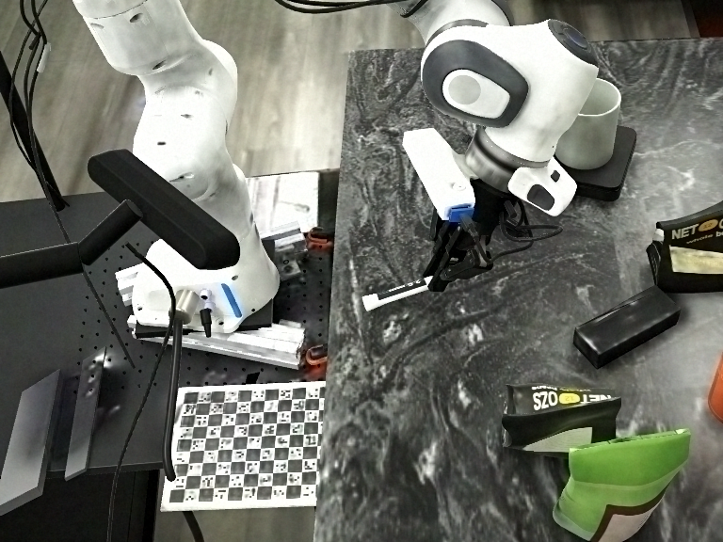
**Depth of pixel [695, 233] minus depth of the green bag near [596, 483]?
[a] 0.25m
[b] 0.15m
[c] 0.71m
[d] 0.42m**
a

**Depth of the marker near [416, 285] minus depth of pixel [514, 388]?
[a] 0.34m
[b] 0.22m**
b

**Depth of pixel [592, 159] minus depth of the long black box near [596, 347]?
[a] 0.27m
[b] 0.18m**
b

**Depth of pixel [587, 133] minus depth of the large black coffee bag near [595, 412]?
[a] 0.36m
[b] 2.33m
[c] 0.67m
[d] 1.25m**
a

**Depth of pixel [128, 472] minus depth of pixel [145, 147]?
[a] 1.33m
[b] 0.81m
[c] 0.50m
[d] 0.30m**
b

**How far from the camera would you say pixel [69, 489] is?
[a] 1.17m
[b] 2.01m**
b

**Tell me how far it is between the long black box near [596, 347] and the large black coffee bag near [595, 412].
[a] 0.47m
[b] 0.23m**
b

